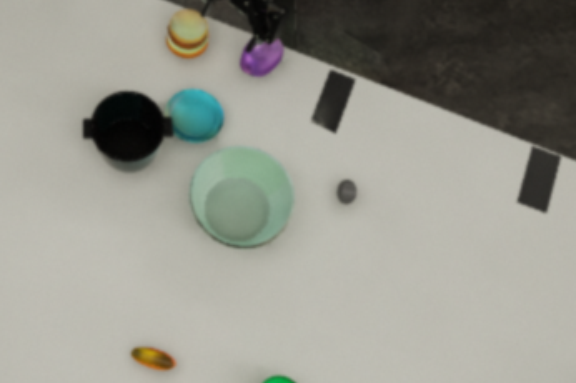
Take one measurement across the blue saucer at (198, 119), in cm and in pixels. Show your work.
Physical span ≈ 9.5 cm
Edge pixels: (183, 90), (207, 141)
Span in pixels = √((207 − 183)² + (141 − 90)²) = 56 px
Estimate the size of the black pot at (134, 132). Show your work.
Physical span ≈ 12.4 cm
Edge pixels: (100, 101), (156, 158)
Span in pixels = √((156 − 100)² + (158 − 101)²) = 80 px
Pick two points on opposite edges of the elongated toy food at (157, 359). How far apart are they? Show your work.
Physical span ≈ 6.9 cm
Edge pixels: (131, 351), (176, 366)
Span in pixels = √((176 − 131)² + (366 − 351)²) = 47 px
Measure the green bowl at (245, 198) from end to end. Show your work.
Physical span ≈ 15.9 cm
Edge pixels: (204, 159), (279, 234)
Span in pixels = √((279 − 204)² + (234 − 159)²) = 106 px
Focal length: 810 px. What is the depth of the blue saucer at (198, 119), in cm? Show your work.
Depth = focal length × physical span / span in pixels = 810 × 9.5 / 56 = 137.4 cm
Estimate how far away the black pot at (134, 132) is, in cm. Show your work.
Depth = focal length × physical span / span in pixels = 810 × 12.4 / 80 = 125.5 cm
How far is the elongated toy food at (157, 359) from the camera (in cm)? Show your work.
Depth = focal length × physical span / span in pixels = 810 × 6.9 / 47 = 118.9 cm
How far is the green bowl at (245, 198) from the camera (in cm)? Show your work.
Depth = focal length × physical span / span in pixels = 810 × 15.9 / 106 = 121.5 cm
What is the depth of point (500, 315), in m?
1.253
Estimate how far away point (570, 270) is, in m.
1.285
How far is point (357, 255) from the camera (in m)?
1.277
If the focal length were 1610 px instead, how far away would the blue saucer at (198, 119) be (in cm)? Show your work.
Depth = focal length × physical span / span in pixels = 1610 × 9.5 / 56 = 273.1 cm
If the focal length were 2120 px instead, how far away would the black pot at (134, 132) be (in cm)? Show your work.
Depth = focal length × physical span / span in pixels = 2120 × 12.4 / 80 = 328.6 cm
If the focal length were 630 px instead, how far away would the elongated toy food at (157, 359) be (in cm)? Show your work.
Depth = focal length × physical span / span in pixels = 630 × 6.9 / 47 = 92.5 cm
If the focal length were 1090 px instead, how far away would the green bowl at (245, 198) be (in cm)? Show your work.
Depth = focal length × physical span / span in pixels = 1090 × 15.9 / 106 = 163.5 cm
